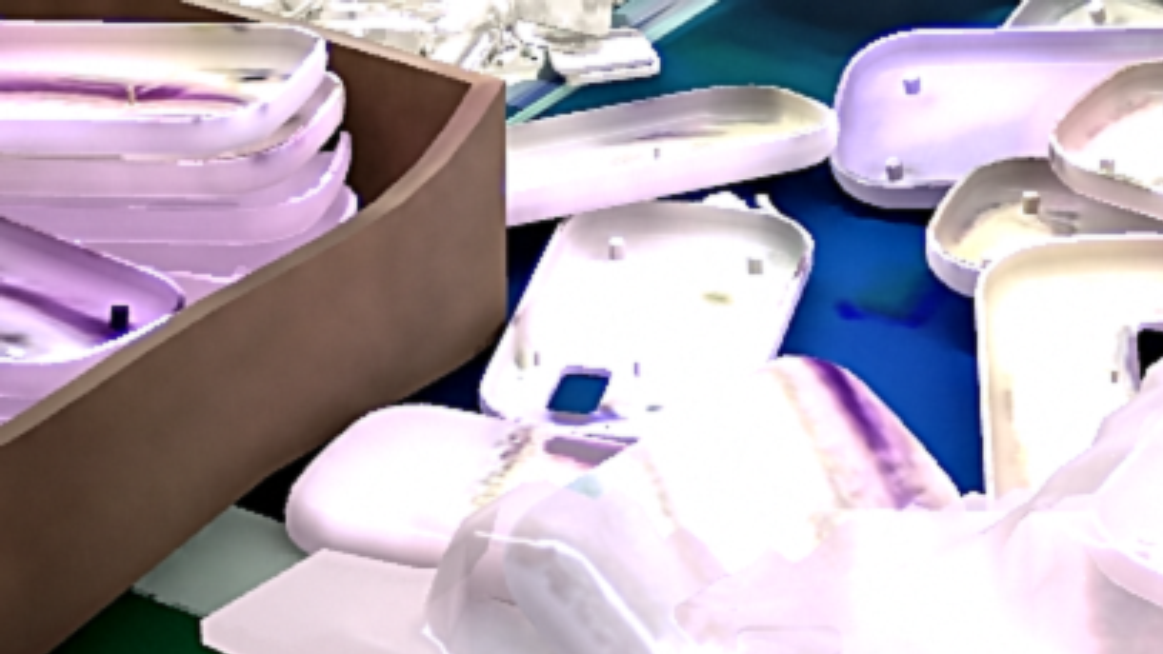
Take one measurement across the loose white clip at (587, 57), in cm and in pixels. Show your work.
True size ≈ 2.0 cm
Endpoints: (551, 61), (653, 51)
Apparent size = √((653 - 551)² + (61 - 51)²) = 102 px
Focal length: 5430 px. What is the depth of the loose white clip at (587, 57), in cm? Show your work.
Distance from the camera = focal length × true size / apparent size = 5430 × 2.0 / 102 = 106.5 cm
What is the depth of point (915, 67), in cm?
105.3
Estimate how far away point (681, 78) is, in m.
1.072
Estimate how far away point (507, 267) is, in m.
1.004
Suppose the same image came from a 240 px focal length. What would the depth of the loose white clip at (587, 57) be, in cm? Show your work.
Distance from the camera = focal length × true size / apparent size = 240 × 2.0 / 102 = 4.7 cm
